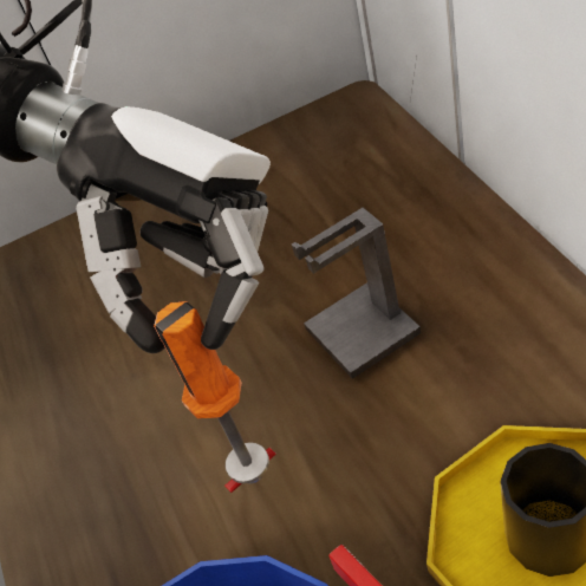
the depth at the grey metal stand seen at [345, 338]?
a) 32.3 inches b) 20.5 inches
a
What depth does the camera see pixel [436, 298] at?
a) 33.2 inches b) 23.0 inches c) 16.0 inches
a
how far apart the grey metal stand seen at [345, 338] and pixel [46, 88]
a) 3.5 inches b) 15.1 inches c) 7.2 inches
b
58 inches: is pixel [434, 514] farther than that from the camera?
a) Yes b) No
b
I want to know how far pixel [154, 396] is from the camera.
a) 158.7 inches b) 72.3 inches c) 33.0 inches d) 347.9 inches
c
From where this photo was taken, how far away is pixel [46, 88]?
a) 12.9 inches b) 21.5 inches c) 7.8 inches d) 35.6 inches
b
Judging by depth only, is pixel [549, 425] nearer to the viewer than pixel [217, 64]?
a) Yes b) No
a
